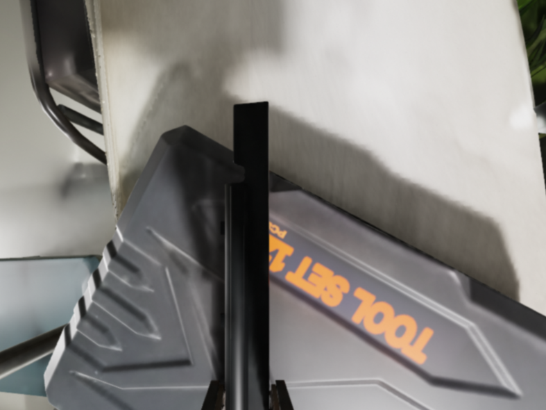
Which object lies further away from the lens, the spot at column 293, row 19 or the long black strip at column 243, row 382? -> the spot at column 293, row 19
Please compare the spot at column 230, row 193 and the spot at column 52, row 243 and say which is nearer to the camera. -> the spot at column 230, row 193
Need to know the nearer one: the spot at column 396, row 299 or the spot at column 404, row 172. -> the spot at column 396, row 299
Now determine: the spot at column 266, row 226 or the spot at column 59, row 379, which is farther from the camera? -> the spot at column 59, row 379
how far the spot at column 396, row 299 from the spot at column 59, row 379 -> 24.1 cm
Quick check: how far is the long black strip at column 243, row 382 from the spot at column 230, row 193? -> 8.2 cm
